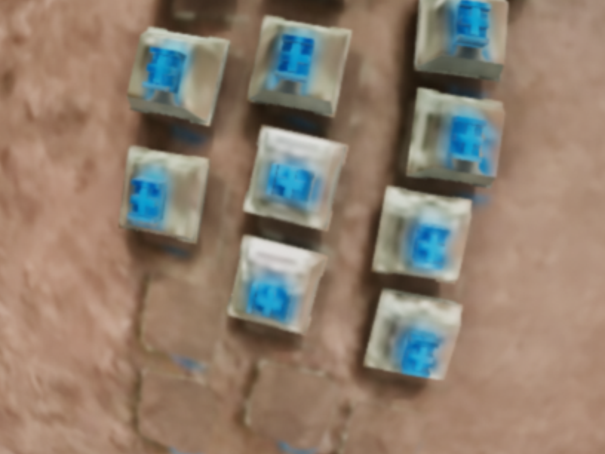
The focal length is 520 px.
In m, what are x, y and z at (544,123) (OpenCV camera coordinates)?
(0.044, -0.019, 0.087)

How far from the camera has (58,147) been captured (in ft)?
0.307

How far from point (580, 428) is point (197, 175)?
9.5cm

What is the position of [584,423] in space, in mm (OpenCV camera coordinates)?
(62, 43, 97)

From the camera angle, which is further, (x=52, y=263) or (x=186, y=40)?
(x=52, y=263)

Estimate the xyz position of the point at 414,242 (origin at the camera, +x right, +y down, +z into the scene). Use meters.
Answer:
(0.017, 0.002, 0.079)

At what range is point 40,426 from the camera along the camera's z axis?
10.6 centimetres

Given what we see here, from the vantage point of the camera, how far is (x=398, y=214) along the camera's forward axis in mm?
82

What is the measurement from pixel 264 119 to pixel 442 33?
0.034m

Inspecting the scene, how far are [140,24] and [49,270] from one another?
5.2 centimetres

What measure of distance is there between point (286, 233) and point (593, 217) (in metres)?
0.059

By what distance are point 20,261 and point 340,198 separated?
6.8 centimetres

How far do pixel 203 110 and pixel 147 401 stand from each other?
6.1cm

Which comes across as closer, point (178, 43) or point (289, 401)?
point (178, 43)

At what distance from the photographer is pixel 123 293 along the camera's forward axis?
9.8 centimetres

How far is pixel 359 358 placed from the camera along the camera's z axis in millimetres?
97

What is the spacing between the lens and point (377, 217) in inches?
3.62

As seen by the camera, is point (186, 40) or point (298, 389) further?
point (298, 389)

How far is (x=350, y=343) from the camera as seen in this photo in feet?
0.317

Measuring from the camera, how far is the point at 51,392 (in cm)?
10.4

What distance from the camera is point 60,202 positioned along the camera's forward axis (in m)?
0.096
